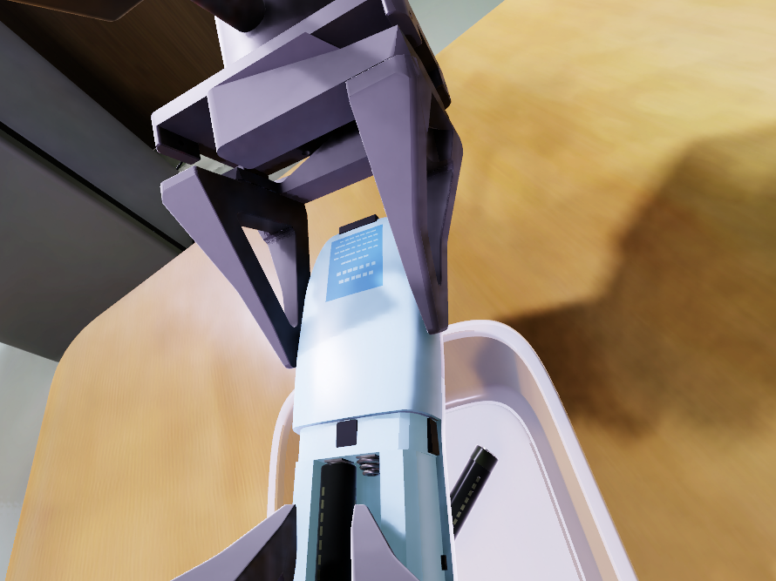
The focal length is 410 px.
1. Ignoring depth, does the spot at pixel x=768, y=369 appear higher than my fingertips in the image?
Yes.
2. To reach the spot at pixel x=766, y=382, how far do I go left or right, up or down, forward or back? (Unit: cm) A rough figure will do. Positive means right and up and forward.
(+16, +2, +5)
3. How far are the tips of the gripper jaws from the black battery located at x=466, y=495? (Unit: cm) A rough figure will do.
8
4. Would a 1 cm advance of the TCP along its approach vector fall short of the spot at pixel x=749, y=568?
Yes.
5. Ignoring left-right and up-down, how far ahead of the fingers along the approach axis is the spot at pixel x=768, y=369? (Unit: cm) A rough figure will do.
5
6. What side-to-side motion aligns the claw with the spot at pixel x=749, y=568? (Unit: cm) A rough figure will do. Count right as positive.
+13
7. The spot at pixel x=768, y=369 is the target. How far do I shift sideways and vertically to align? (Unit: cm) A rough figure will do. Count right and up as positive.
(+16, +2)
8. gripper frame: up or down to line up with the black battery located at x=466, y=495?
down
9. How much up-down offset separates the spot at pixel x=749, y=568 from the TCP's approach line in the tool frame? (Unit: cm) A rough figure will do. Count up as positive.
-3
